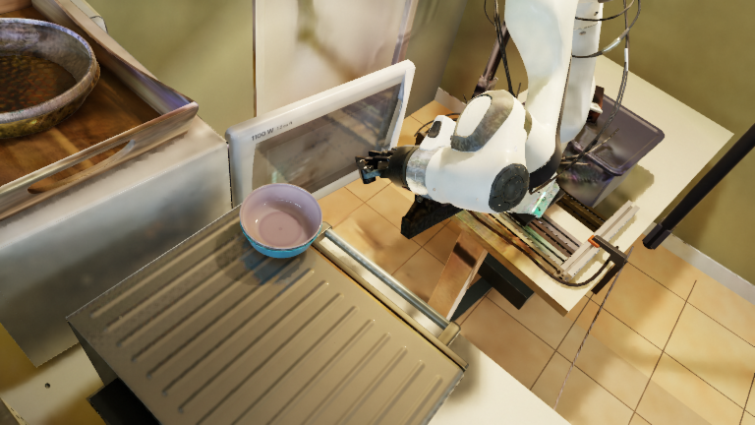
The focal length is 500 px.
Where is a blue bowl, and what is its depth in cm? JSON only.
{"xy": [285, 253], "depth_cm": 69.4}
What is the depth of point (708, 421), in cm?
199.4
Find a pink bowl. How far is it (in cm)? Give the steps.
Position in the image: (292, 212)
Opposite edges: (239, 216), (322, 216)
Apparent size = 322 − 239 = 83 px
True size ≈ 11.5 cm
Depth = focal length × true size / apparent size = 500 × 11.5 / 83 = 69.3 cm
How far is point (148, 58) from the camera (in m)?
1.35
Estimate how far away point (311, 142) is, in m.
0.95
